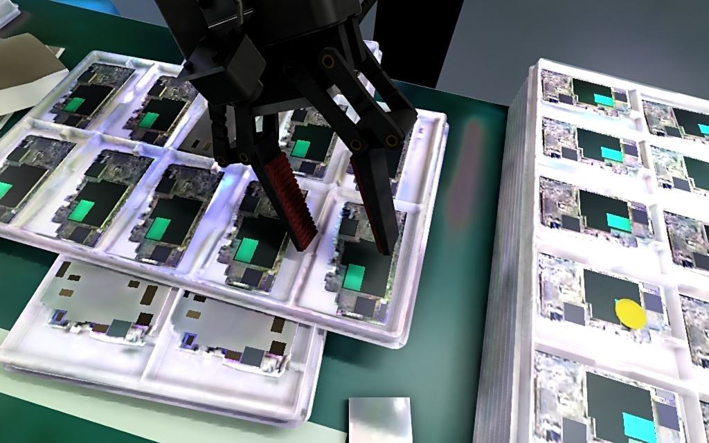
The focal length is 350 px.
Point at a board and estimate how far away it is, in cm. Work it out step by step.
Position in the image: (236, 329)
Edge pixels: (173, 318), (290, 352)
Size in the image = √((290 - 173)² + (352 - 318)²) = 122 px
True size ≈ 9.2 cm
Depth = focal length · true size / size in the image = 350 · 9.2 / 122 = 26.4 cm
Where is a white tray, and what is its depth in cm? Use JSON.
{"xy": [264, 394], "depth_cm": 23.8}
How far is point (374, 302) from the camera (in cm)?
25.3
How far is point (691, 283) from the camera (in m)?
0.27
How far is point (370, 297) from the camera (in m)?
0.26
